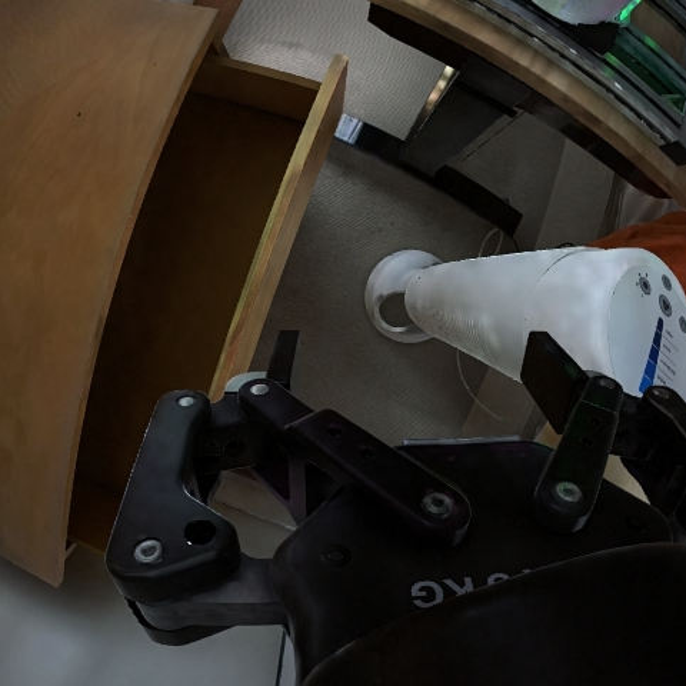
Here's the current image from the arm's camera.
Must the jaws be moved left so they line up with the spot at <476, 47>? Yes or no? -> No.
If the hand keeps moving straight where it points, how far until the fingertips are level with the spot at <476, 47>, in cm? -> Roughly 35.9 centimeters ahead of the tips.
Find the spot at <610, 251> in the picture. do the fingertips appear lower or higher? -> In the picture, the fingertips appear lower than the spot at <610, 251>.
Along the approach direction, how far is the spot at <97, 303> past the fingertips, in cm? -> 24.7 centimeters.
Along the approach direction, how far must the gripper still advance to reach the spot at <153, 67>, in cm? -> Around 33.2 centimeters to go.
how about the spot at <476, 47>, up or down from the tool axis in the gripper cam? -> Camera frame says up.
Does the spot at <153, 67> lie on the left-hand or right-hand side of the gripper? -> I'd say left.
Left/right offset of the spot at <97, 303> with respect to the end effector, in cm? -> Something like 28.0 centimeters to the left.
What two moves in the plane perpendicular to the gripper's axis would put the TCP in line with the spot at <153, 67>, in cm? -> Move 22.6 centimeters to the left and 16.9 centimeters up.
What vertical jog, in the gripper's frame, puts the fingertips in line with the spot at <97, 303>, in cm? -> The gripper's vertical error to the spot at <97, 303>, expressed in its own frame, is 8.0 centimeters down.
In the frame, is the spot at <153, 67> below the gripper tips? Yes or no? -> No.
